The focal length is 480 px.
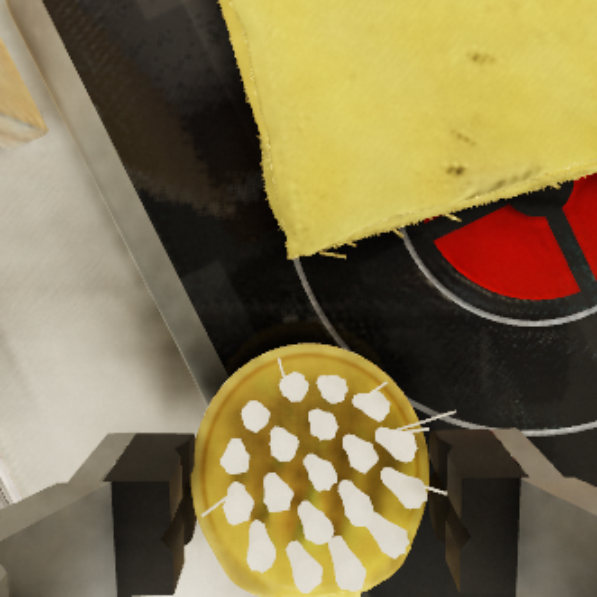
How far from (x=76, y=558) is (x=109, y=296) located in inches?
2.09

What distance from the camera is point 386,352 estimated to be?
0.343 feet

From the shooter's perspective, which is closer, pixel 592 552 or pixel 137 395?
pixel 592 552

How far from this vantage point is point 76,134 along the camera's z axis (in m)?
0.10

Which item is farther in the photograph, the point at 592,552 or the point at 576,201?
the point at 576,201

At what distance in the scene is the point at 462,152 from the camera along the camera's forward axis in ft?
0.30

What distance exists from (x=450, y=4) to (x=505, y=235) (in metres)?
0.05

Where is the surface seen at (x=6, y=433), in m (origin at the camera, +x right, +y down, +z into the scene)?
(-0.064, 0.028, 0.110)

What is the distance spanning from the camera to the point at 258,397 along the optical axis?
0.294 ft

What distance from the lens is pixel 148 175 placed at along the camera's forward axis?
98 millimetres

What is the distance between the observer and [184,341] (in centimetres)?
10.3

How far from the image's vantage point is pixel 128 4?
3.66 inches

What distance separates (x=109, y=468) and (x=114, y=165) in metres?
0.06

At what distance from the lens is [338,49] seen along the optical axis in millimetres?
88

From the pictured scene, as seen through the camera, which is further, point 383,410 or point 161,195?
point 161,195

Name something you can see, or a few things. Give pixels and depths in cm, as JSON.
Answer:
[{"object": "yellow brush", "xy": [298, 534], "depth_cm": 8.6}]

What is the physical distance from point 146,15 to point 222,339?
0.07 metres

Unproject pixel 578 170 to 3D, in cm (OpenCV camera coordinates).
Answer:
(5.7, -2.7, 9.6)
